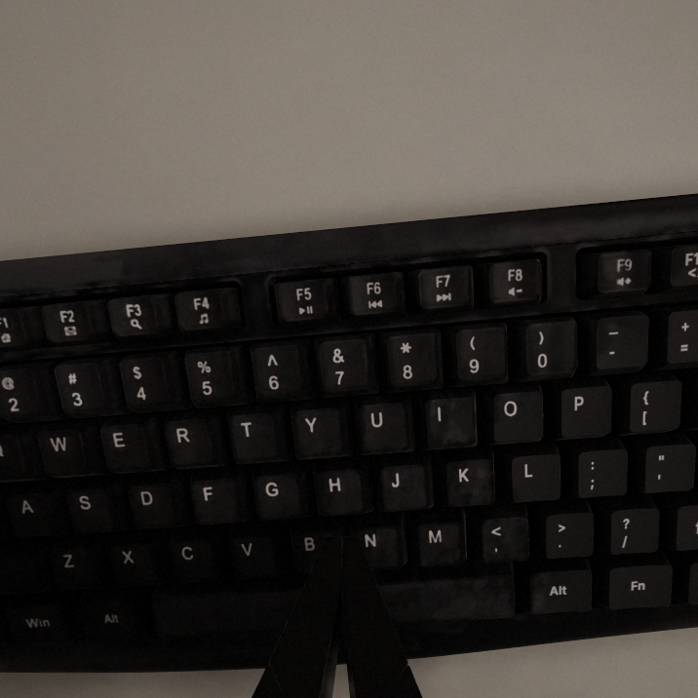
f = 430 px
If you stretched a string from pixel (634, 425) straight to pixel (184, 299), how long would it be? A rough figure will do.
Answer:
13 cm
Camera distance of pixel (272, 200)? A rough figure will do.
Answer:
14 cm
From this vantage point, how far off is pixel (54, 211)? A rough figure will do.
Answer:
14 cm
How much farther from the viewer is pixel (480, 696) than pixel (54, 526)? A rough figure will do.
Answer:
3 cm
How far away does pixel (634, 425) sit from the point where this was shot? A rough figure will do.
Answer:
12 cm
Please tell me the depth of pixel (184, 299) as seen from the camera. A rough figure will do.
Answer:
12 cm
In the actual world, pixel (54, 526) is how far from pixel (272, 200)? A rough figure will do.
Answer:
12 cm
